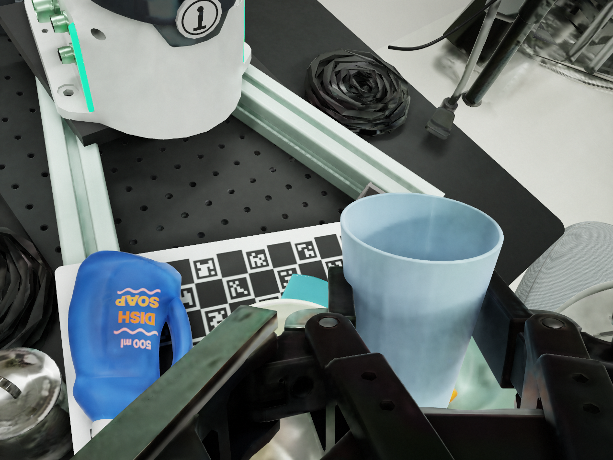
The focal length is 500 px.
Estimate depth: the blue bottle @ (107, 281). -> roughly 31.1 centimetres
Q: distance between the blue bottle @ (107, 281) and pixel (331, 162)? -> roughly 24.6 centimetres
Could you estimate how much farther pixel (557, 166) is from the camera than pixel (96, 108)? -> roughly 139.4 centimetres
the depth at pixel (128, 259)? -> roughly 32.2 centimetres
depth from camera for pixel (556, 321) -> roughly 12.3 centimetres
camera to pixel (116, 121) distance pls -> roughly 41.3 centimetres
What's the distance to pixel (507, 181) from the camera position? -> roughly 58.3 centimetres
